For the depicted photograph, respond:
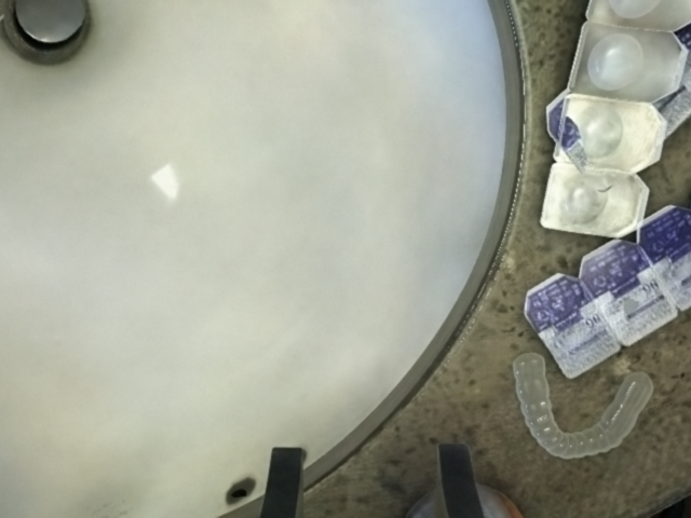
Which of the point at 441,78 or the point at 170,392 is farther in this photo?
the point at 170,392

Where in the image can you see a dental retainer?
(568, 446)

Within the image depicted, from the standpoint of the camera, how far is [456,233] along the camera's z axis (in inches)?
12.78

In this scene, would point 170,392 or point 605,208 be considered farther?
point 170,392

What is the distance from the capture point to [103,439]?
1.206 feet

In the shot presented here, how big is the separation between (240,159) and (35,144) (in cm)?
13.0

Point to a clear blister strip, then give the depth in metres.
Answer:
(621,50), 0.245 metres

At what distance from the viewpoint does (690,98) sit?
262 millimetres

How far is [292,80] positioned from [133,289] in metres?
0.17

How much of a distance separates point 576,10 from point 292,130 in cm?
18.6

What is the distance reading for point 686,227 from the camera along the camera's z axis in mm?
272

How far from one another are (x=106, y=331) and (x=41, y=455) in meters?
0.08

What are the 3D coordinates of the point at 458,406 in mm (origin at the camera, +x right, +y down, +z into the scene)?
(53, 70, 285)

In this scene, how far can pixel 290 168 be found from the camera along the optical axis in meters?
0.39

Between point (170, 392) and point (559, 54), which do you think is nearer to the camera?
point (559, 54)

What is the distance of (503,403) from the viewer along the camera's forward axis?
287 mm

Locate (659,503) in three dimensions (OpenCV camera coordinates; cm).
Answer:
(15.7, 12.3, 30.2)

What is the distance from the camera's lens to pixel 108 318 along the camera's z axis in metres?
0.39

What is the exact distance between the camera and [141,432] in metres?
0.37
